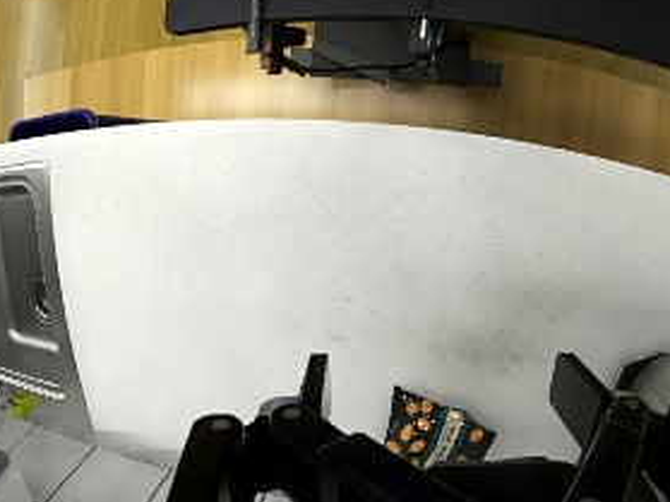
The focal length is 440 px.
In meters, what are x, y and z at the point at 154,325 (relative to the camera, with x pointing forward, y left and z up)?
(0.669, 0.295, -0.111)

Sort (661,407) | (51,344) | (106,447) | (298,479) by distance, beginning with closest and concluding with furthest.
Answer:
(298,479) < (661,407) < (106,447) < (51,344)

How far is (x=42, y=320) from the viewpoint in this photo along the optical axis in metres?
0.913

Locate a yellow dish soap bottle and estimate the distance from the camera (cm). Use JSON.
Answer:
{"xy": [10, 407], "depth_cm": 73.4}

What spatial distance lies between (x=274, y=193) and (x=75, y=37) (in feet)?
5.288

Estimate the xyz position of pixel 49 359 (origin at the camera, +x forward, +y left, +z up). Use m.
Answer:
(0.873, 0.685, -0.219)

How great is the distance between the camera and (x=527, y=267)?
1.713ft

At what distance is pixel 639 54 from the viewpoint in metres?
0.427

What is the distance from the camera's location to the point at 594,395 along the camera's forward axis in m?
0.115

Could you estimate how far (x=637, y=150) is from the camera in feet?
3.815

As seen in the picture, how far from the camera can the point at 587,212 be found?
488mm

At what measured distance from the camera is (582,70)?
3.789 ft

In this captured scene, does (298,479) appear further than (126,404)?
No

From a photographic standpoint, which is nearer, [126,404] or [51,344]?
[126,404]

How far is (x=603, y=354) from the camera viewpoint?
52.1 cm

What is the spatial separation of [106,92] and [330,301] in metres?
1.475

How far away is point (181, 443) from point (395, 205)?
57.1cm

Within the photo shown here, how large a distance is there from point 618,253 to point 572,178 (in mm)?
118
